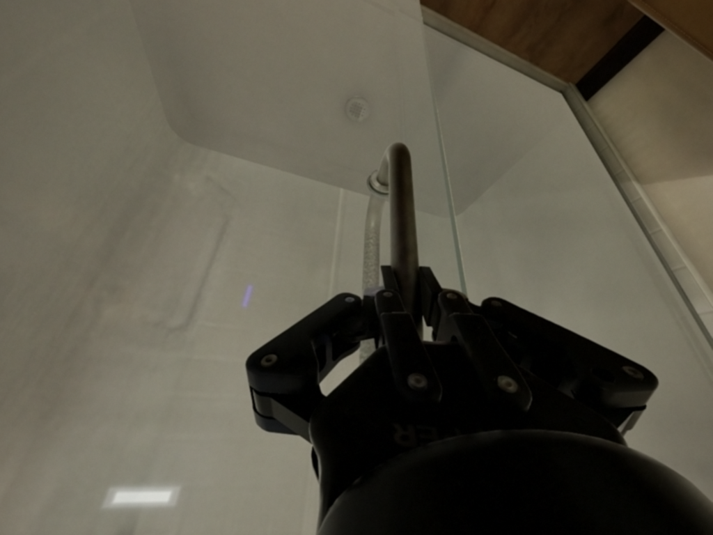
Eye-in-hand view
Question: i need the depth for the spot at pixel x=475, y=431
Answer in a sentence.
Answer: The camera depth at the spot at pixel x=475, y=431 is 6.6cm.

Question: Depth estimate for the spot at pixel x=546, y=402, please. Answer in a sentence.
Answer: The camera's distance to the spot at pixel x=546, y=402 comes out to 7.5cm.

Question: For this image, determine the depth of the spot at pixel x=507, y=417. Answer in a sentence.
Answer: From the viewpoint of this photo, the spot at pixel x=507, y=417 is 6.8cm away.

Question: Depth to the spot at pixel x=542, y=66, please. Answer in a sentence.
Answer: From the lens, the spot at pixel x=542, y=66 is about 98.3cm away.

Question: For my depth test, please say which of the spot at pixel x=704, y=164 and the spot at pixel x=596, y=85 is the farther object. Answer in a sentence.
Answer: Looking at the spot at pixel x=704, y=164 and the spot at pixel x=596, y=85, the one further back is the spot at pixel x=596, y=85.

